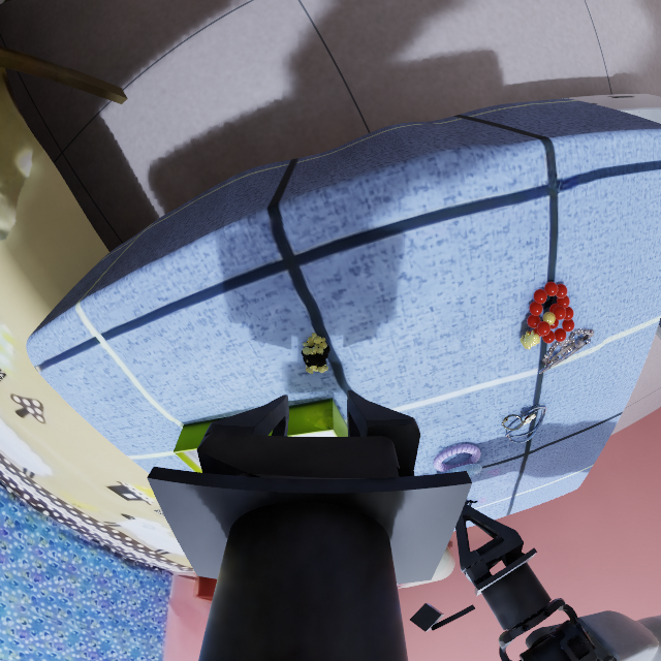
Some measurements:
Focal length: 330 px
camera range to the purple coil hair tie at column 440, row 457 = 0.32 m
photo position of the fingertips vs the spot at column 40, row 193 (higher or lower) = lower
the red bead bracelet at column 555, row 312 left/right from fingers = right by 0.17 m
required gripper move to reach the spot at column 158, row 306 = left by 0.11 m, up by 0.05 m and forward by 0.03 m
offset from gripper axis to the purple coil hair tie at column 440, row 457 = right by 0.12 m and down by 0.13 m
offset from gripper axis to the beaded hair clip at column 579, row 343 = right by 0.22 m and up by 0.02 m
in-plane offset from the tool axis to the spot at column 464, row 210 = right by 0.08 m and up by 0.11 m
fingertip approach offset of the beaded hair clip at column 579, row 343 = 0.04 m
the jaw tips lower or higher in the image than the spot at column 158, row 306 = lower
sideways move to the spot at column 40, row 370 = left by 0.29 m
